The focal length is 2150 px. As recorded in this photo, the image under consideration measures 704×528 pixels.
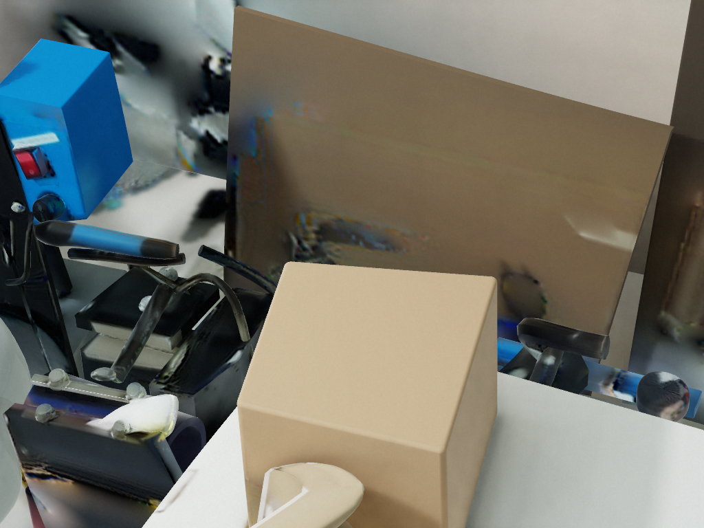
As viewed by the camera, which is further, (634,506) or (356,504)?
(634,506)

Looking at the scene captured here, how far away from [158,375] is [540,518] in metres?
0.574

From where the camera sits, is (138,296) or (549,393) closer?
(549,393)

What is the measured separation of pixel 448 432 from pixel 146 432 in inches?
21.11

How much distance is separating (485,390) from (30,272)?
659mm

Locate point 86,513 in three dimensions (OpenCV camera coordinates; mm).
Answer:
(-237, 222, 1917)

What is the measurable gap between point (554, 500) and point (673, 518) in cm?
8.3

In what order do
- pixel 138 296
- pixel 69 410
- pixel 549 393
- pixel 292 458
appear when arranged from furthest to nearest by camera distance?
pixel 138 296
pixel 69 410
pixel 549 393
pixel 292 458

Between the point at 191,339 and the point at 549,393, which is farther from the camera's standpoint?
the point at 191,339

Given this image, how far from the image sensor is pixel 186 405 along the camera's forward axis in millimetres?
1948

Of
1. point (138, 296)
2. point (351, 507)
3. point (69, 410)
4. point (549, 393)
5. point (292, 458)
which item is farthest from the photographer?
point (138, 296)

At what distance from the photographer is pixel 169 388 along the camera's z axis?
1.944 metres

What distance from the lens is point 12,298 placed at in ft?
6.678

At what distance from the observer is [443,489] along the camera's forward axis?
4.503ft

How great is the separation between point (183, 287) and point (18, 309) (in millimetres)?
175

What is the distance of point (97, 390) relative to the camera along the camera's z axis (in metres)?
1.881

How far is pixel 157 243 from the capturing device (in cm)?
183.4

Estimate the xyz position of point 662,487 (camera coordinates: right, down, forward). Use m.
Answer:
(0.216, 0.155, 1.496)

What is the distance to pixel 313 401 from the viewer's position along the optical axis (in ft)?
4.577

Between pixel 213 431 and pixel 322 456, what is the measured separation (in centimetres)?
59.9

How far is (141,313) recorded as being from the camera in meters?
2.020

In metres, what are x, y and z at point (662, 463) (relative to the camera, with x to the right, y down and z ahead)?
(0.219, 0.140, 1.515)

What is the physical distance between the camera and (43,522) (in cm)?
194.9
